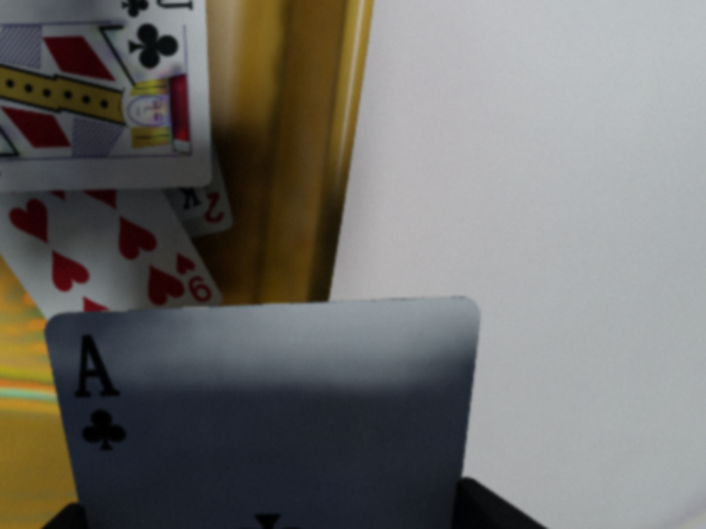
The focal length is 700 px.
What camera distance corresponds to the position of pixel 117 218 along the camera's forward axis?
8.25 inches

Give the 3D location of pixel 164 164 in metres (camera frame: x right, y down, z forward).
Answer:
(-0.057, -0.029, 0.203)

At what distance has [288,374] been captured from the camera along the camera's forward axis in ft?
0.306

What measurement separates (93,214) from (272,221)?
5.6 cm

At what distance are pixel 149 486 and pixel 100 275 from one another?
132mm

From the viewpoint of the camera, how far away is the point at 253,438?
0.317ft

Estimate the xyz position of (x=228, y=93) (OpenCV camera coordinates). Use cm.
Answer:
(-4.0, -5.1, 21.3)

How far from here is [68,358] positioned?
88 mm

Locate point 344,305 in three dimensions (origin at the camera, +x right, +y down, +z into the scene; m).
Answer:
(-0.002, 0.006, 0.090)

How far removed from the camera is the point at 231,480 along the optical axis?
99 mm

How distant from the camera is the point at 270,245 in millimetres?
222

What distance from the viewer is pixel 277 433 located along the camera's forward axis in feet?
0.318

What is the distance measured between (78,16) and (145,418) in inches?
5.30

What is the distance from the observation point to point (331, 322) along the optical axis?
91 mm

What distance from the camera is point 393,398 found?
9.7cm
